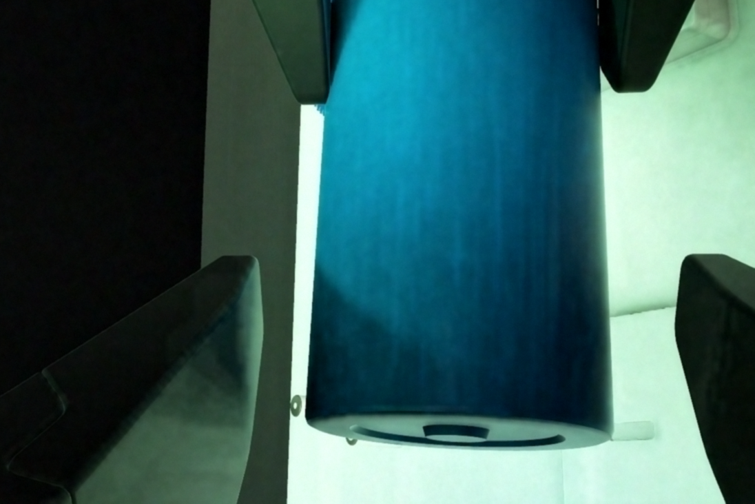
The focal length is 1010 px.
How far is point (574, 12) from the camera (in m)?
0.112
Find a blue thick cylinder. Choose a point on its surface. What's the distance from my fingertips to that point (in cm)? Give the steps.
Where the fingertips would meet: pixel (464, 300), depth: about 11.2 cm
Blue thick cylinder: pixel (472, 22), depth: about 10.6 cm
Ahead = object depth - fingertip depth = 10.6 - 11.2 = -0.6 cm
Right of the fingertips: about 0.0 cm
Down from the fingertips: about -3.0 cm
Straight-line distance = sqrt(ahead^2 + right^2 + down^2) = sqrt((-0.6)^2 + 0.0^2 + (-3.0)^2) = 3.1 cm
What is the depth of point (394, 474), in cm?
33.2
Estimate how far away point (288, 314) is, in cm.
43.0
